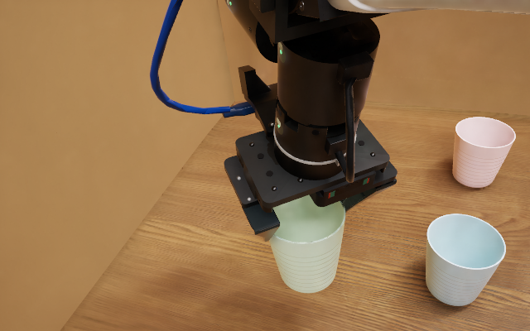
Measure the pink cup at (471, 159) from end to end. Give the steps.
Real span: about 10.3 cm
Edge pixels: (460, 182), (492, 118)
Apparent span = sqrt((492 - 460)^2 + (182 - 118)^2) = 72 px
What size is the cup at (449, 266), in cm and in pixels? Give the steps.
Real span: about 9.9 cm
Edge pixels: (432, 293), (481, 220)
Apparent span = sqrt((481 - 432)^2 + (293 - 220)^2) = 88 px
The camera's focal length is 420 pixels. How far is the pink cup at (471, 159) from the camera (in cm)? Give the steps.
Distance = focal length * real span / apparent span = 420 * 10.3 / 72 = 60.1 cm
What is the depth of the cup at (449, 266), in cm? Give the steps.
Distance = focal length * real span / apparent span = 420 * 9.9 / 88 = 47.2 cm
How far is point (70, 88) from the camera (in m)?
0.467
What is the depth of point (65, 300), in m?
0.497
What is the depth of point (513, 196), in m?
0.595
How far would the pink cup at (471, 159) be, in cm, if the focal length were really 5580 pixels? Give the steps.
Distance = focal length * real span / apparent span = 5580 * 10.3 / 72 = 798.3 cm
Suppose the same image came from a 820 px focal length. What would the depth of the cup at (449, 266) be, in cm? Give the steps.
Distance = focal length * real span / apparent span = 820 * 9.9 / 88 = 92.2 cm
